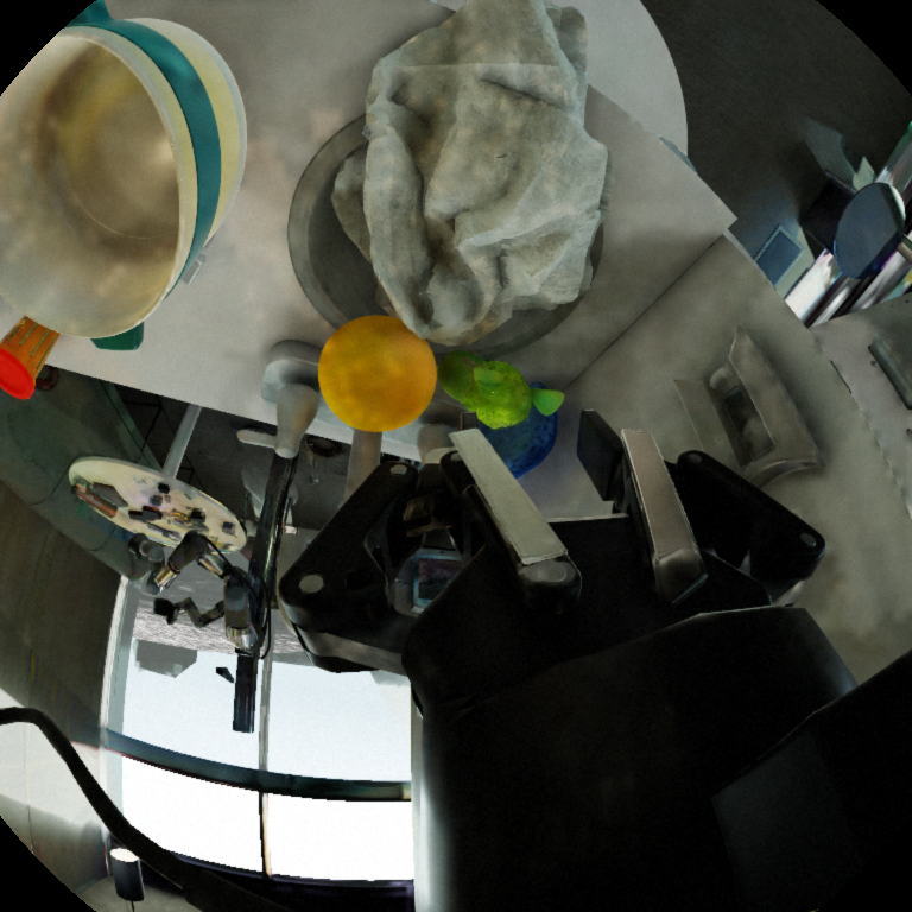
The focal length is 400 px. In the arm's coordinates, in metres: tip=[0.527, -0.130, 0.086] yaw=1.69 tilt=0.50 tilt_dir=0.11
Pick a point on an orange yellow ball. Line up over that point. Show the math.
Orange yellow ball: at (384, 366)
Spot straight below the gripper: (507, 318)
Offset right in the image ≈ -0.063 m
Offset up in the image ≈ 0.006 m (measured in the arm's xy plane; from this camera angle, the point appears below the landing spot)
Image right, in the arm's axes = (cos(yaw), sin(yaw)) = (cos(1.69), sin(1.69)) = (-0.119, 0.993)
Image up, in the arm's axes = (-sin(yaw), cos(yaw)) = (-0.993, -0.119)
Move = offset right × image right + offset up × image up = -0.063 × (-0.119, 0.993) + 0.006 × (-0.993, -0.119) = (0.002, -0.063) m
Goal = tip + move = (0.527, -0.130) + (0.002, -0.063) = (0.529, -0.193) m
Length of the move = √(0.002² + (-0.063)²) = 0.063 m
Lined up to begin with (within 0.02 m)? 0.063 ≥ 0.02, so no
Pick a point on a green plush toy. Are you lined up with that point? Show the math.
Green plush toy: at (501, 406)
Spot straight below the gripper: (507, 318)
Offset right in the image ≈ -0.006 m
Offset up in the image ≈ -0.025 m
Image right, in the arm's axes = (cos(yaw), sin(yaw)) = (cos(1.69), sin(1.69)) = (-0.119, 0.993)
Image up, in the arm's axes = (-sin(yaw), cos(yaw)) = (-0.993, -0.119)
Move = offset right × image right + offset up × image up = -0.006 × (-0.119, 0.993) + (-0.025) × (-0.993, -0.119) = (0.026, -0.003) m
Goal = tip + move = (0.527, -0.130) + (0.026, -0.003) = (0.553, -0.133) m
Length of the move = √(0.026² + (-0.003)²) = 0.026 m
Lined up (within 0.02 m)? 0.026 ≥ 0.02, so no
